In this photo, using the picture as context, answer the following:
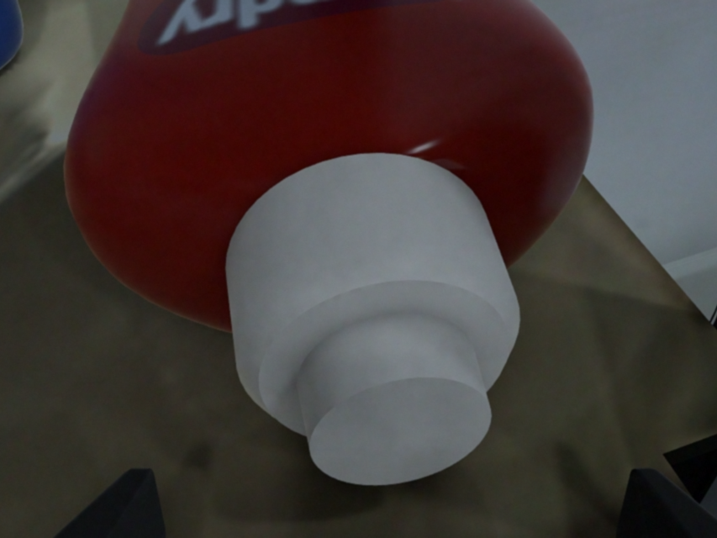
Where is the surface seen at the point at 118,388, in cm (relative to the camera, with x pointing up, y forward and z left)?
(-2.3, 15.2, 4.7)

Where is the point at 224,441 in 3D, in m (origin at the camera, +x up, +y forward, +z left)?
(-0.032, 0.143, 0.025)

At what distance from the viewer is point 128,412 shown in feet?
0.487

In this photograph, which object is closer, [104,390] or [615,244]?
[104,390]

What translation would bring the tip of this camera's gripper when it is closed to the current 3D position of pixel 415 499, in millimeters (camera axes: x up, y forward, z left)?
(-9, 31, -6)

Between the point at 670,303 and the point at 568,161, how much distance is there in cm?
4.8

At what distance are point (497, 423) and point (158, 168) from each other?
76 millimetres

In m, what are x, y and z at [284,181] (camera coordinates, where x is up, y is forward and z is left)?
(0.013, 0.113, 0.011)

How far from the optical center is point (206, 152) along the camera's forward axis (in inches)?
4.71

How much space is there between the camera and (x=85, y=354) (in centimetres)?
15.8

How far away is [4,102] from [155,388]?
0.373 feet

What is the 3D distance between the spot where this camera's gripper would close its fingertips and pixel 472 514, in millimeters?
35

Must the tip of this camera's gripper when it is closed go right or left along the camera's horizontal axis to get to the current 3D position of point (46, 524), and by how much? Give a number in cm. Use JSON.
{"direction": "left", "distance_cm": 5.8}

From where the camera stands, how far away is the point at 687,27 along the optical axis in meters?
0.537

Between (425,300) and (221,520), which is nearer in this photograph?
(425,300)

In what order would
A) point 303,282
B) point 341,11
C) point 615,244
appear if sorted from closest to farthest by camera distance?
1. point 303,282
2. point 341,11
3. point 615,244

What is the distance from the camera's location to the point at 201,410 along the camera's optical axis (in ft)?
0.486

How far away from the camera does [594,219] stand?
0.181 metres

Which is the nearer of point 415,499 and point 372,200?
point 372,200

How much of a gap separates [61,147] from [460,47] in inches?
4.83

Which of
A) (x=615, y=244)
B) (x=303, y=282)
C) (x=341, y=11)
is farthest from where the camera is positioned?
(x=615, y=244)

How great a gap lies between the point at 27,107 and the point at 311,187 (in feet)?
0.462

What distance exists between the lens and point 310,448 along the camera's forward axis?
0.347 ft

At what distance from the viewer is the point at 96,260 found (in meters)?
0.176

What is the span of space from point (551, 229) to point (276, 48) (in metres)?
0.082

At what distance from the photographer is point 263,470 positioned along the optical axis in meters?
0.139
